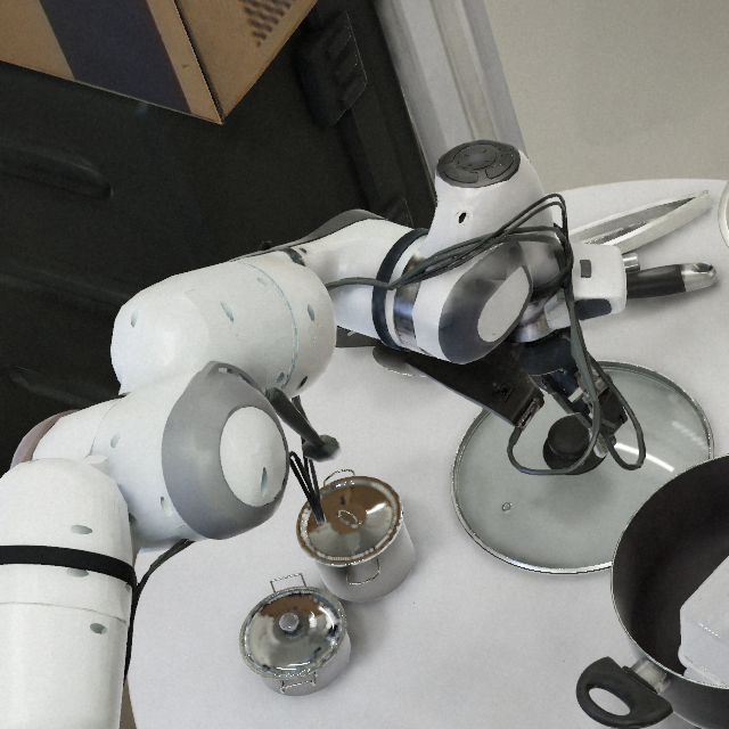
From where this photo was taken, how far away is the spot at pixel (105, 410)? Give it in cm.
Somewhere near 180 centimetres.
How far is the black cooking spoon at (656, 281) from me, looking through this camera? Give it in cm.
250 centimetres or so.
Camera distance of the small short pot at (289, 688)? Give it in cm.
Around 231 centimetres.
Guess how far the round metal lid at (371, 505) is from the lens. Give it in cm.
235 centimetres from the camera.
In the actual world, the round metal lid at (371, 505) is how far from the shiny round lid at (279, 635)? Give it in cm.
About 15 centimetres apart.
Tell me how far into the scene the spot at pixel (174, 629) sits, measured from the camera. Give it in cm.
241 centimetres or so.
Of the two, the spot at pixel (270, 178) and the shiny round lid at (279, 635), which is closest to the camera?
It looks like the shiny round lid at (279, 635) is nearer.
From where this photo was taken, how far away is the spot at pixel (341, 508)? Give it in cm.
The camera is 236 centimetres from the spot at pixel (341, 508).
